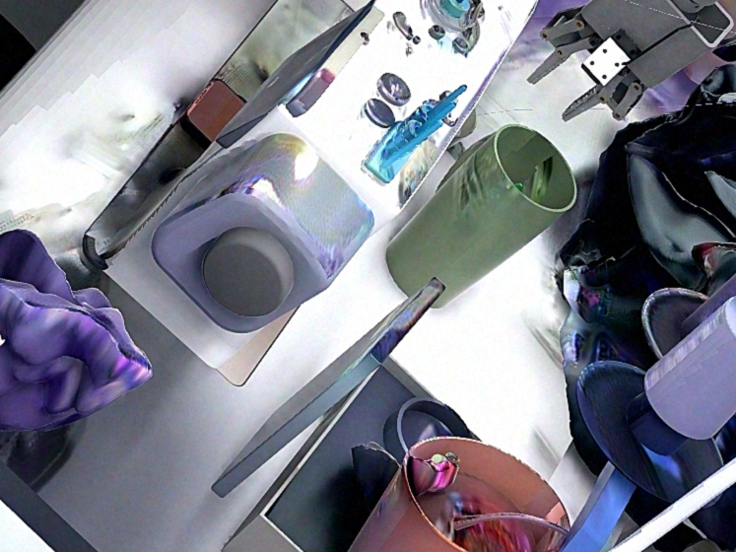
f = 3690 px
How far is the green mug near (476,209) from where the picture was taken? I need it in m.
3.16 m
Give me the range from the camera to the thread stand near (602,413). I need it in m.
2.78 m
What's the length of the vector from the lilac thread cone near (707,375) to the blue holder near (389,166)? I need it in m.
0.33 m
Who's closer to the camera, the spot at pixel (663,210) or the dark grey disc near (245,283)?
The dark grey disc near (245,283)
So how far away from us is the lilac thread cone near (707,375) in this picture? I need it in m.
2.72 m
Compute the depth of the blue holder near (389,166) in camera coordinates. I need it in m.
2.90 m
